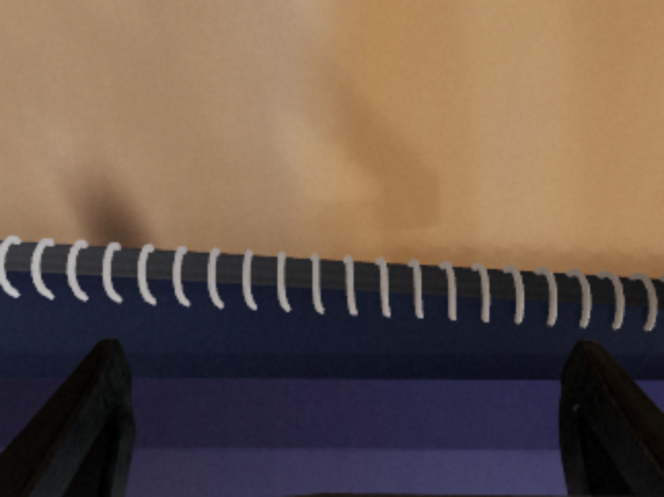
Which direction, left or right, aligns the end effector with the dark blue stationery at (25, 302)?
left
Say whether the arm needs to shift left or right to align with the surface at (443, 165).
right
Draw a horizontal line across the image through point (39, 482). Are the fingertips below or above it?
above
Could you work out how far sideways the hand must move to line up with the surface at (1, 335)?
left: 0.088 meters
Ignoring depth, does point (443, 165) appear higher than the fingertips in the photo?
yes
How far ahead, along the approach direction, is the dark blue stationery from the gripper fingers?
~0.024 meters
